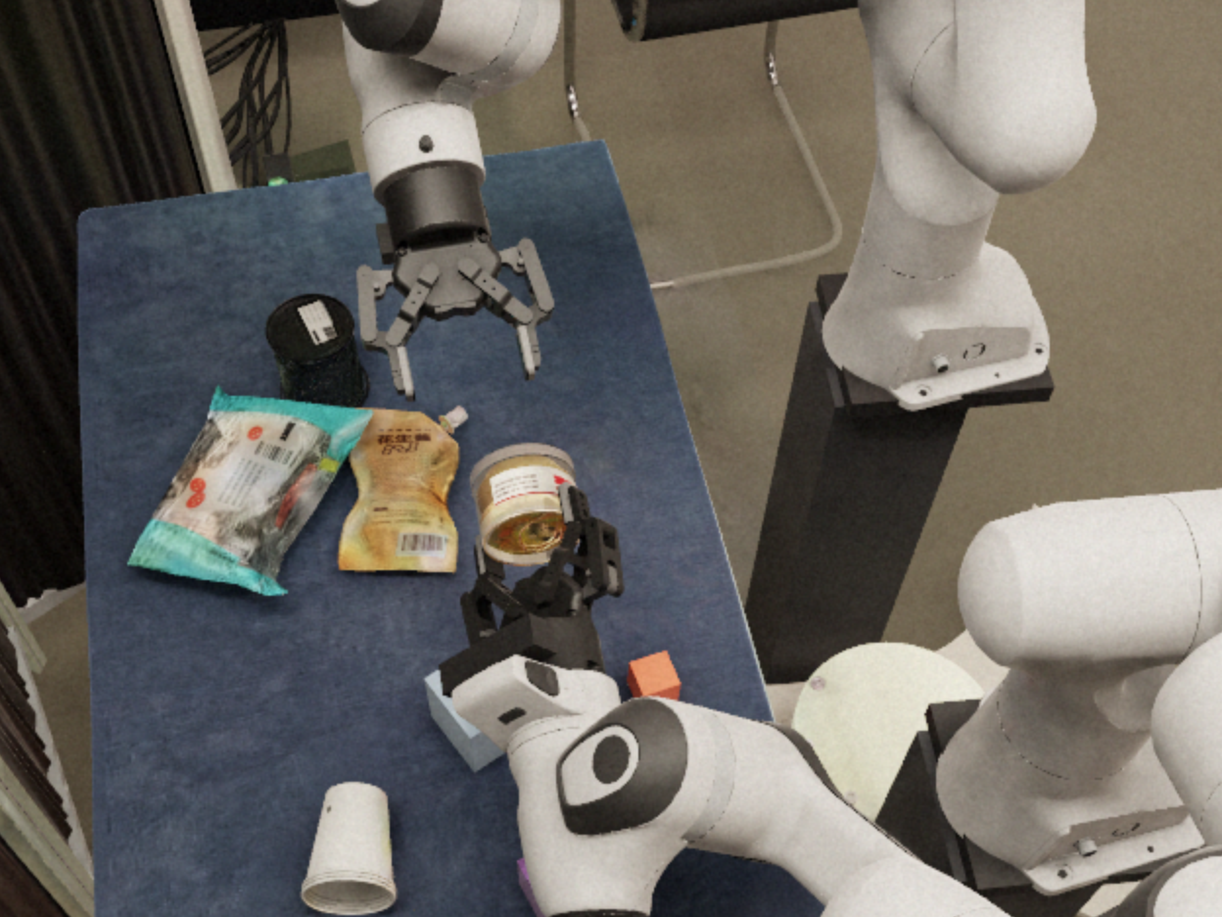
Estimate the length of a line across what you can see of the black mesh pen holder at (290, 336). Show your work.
Actual span ≈ 7.9 cm
Edge pixels: (276, 364), (356, 344)
Span in the image = √((356 - 276)² + (364 - 344)²) = 82 px
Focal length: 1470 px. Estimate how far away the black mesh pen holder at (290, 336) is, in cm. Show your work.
Distance from the camera = focal length × actual span / span in the image = 1470 × 7.9 / 82 = 141.6 cm
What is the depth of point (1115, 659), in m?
0.920
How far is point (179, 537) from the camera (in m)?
1.341
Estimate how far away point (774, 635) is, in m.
1.876
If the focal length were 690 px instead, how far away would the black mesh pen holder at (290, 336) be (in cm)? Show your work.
Distance from the camera = focal length × actual span / span in the image = 690 × 7.9 / 82 = 66.5 cm
